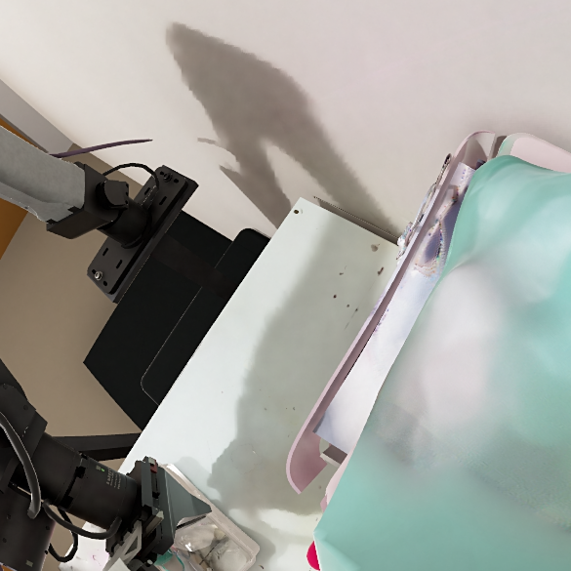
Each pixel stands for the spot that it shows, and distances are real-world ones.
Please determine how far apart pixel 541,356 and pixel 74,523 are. 209.3 centimetres.
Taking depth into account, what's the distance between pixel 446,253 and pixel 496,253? 4.3 centimetres.
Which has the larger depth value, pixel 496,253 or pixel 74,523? Pixel 74,523.
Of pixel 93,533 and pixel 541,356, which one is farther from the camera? Pixel 93,533.
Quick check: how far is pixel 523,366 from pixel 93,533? 27.2 centimetres.
